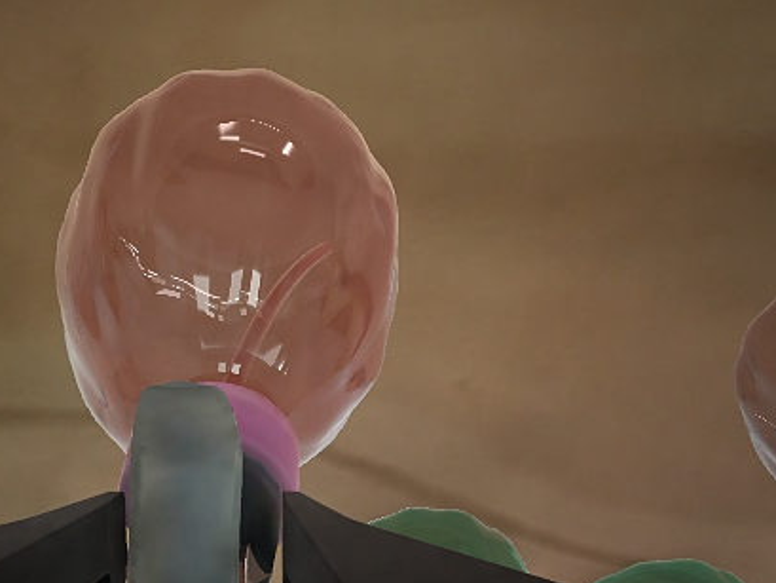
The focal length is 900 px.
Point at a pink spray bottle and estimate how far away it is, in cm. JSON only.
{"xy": [188, 238], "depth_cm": 17.8}
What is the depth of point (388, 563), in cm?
8.2
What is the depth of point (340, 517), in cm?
11.1
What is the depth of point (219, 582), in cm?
11.6
